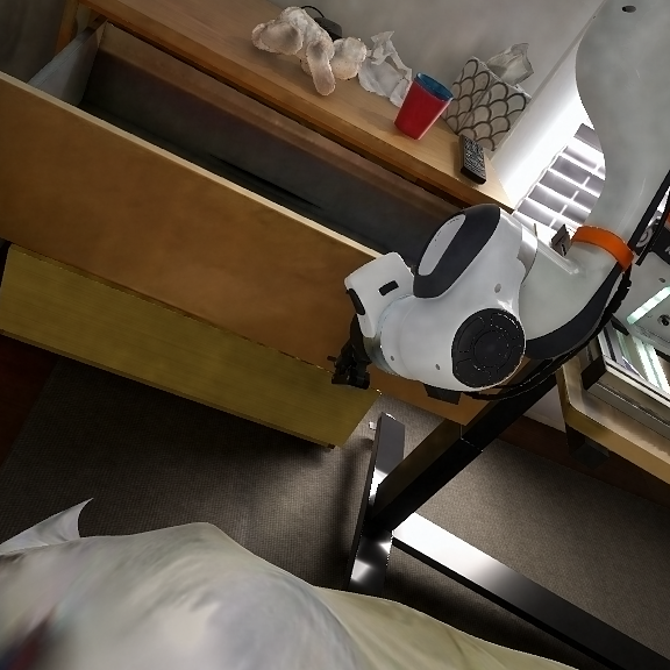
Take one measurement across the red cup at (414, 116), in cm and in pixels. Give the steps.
True span ≈ 8.1 cm
Opposite edges: (404, 133), (430, 93)
Apparent span = sqrt((430 - 404)^2 + (133 - 93)^2) = 48 px
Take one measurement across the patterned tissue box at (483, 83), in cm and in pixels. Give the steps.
True span ≈ 15.3 cm
Opposite edges: (462, 69), (523, 110)
Apparent span = sqrt((523 - 462)^2 + (110 - 69)^2) = 73 px
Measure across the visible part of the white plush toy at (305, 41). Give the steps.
True span ≈ 16.0 cm
Opposite edges: (275, 19), (353, 76)
Apparent span = sqrt((353 - 275)^2 + (76 - 19)^2) = 97 px
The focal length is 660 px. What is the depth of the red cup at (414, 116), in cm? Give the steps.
Distance from the camera = focal length * true span / apparent span = 660 * 8.1 / 48 = 111.4 cm
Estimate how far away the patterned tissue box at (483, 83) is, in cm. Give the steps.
Distance from the camera = focal length * true span / apparent span = 660 * 15.3 / 73 = 138.3 cm
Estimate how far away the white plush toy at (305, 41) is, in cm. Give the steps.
Distance from the camera = focal length * true span / apparent span = 660 * 16.0 / 97 = 108.9 cm
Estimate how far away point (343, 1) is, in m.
1.443
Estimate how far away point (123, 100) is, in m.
1.152
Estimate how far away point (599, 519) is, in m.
1.955
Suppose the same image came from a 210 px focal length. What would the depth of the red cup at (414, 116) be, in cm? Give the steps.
Distance from the camera = focal length * true span / apparent span = 210 * 8.1 / 48 = 35.4 cm
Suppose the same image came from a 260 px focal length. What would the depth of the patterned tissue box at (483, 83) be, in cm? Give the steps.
Distance from the camera = focal length * true span / apparent span = 260 * 15.3 / 73 = 54.5 cm
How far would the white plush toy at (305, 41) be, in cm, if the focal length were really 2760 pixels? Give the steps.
Distance from the camera = focal length * true span / apparent span = 2760 * 16.0 / 97 = 455.3 cm
